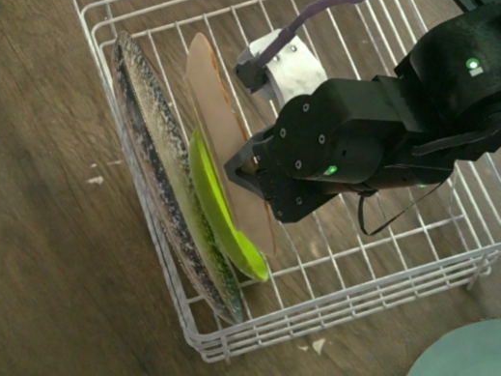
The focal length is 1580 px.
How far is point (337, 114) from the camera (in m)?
1.029
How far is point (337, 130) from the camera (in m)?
1.028
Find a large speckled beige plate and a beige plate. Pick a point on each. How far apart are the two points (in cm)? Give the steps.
Large speckled beige plate: at (148, 143), depth ≈ 123.0 cm
Beige plate: at (243, 212), depth ≈ 126.9 cm
Gap across the image ≈ 9.4 cm
Depth gap = 126.9 - 123.0 = 3.9 cm
Total distance = √(gap across the image² + depth gap²) = √(9.4² + 3.9²) = 10.2 cm
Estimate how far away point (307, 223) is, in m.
1.499
